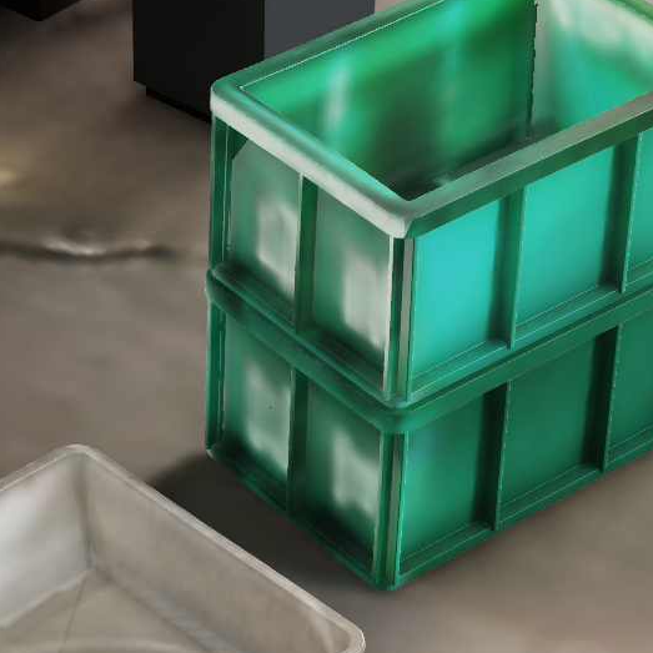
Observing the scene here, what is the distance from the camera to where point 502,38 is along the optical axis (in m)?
2.38

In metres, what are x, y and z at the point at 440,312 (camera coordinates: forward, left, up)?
(2.188, -0.070, 0.008)

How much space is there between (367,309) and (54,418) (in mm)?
322

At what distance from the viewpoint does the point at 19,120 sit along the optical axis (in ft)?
9.00

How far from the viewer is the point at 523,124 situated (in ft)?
8.02

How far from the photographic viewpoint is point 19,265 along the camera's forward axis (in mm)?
2577

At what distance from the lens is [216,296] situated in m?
2.31

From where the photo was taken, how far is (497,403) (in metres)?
2.26

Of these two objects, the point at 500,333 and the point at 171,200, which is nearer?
the point at 500,333

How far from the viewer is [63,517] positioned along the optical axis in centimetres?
226.3

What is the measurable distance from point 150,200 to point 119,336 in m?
0.18

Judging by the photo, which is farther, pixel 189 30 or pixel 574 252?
pixel 189 30

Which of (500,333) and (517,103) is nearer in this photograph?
(500,333)

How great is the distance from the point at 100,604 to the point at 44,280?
0.38 m

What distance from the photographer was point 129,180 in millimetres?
2675

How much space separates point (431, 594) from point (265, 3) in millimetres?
558

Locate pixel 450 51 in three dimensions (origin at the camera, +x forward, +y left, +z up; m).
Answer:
(2.352, -0.082, 0.182)

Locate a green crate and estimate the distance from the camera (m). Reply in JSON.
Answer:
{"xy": [351, 235], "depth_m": 2.176}
